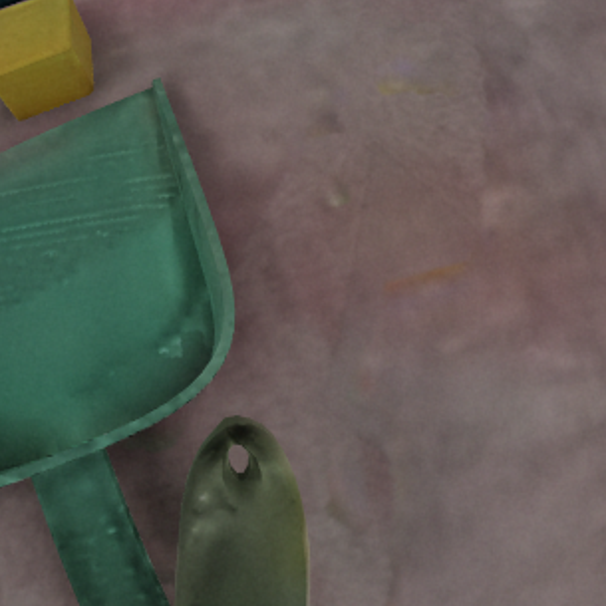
- Find the distance between the yellow cube at (30,80) and the camera. (Unit: inches) Digits only.
= 7.6
- Is the gap between the camera and point (6,100) smaller than 5 in? (yes/no)
= No
- What depth does the camera see point (78,76) at, in inches? Digits only.
= 8.1
- Say the depth of point (183,199). (Unit: inches) Digits only.
= 8.0
- Depth reading at point (78,227), in inches? Digits only.
= 7.8
- Find the real distance, not the image one, between point (78,76) and the yellow cube at (30,80). (Unit: inches) Digits only.
= 0.8
